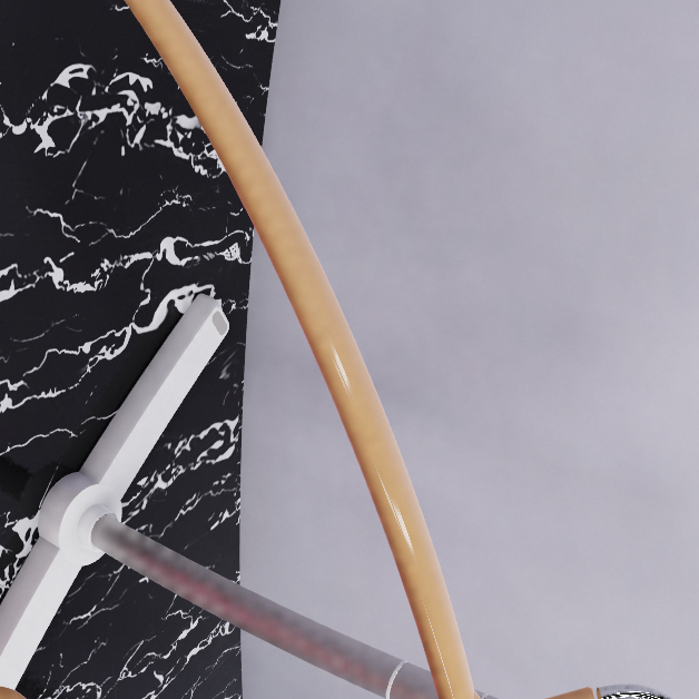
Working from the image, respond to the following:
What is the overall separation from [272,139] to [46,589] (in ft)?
1.206

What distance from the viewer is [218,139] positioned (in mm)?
112

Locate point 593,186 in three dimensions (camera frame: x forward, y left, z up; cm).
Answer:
(45.5, -15.7, 10.7)

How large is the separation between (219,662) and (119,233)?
465 mm

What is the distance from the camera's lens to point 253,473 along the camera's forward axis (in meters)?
0.670

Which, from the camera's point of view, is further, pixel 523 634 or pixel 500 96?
pixel 523 634

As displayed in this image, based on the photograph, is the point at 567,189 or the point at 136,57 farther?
the point at 567,189

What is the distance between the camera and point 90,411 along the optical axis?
0.477 m

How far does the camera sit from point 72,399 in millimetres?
459

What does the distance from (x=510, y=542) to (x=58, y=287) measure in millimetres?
378

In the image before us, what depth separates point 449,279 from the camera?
0.524 m

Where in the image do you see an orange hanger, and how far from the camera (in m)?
(220, 115), 0.112 m

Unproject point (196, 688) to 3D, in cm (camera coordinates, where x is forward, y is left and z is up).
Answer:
(67.8, 16.1, -33.3)

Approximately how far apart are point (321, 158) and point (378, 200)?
58 millimetres

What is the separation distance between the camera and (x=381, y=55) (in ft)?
1.656

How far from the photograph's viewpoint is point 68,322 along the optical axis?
44.0 centimetres

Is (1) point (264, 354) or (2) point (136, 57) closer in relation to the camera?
(2) point (136, 57)

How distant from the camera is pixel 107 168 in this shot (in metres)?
0.433
